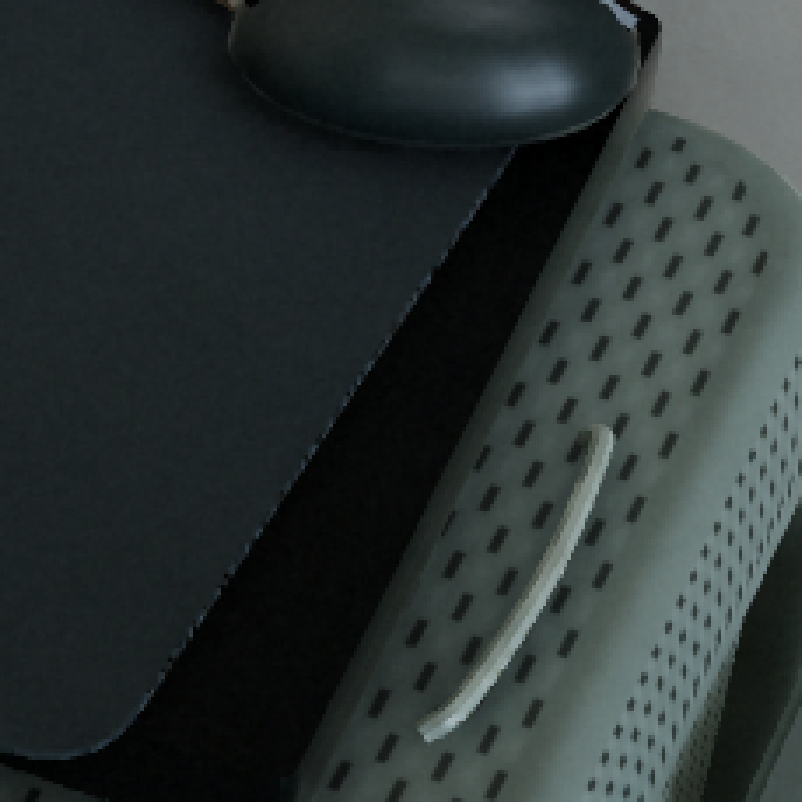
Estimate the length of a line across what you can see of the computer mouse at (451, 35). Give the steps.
Real size ≈ 9.6 cm
Endpoints: (235, 21), (637, 47)
Size in pixels = √((637 − 235)² + (47 − 21)²) = 403 px
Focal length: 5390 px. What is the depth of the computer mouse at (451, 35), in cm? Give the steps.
Distance = focal length × real size / size in pixels = 5390 × 9.6 / 403 = 128.4 cm
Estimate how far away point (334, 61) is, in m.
1.274
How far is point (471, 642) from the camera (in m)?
1.194
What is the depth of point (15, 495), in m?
1.184
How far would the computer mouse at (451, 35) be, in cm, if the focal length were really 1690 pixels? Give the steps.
Distance = focal length × real size / size in pixels = 1690 × 9.6 / 403 = 40.3 cm
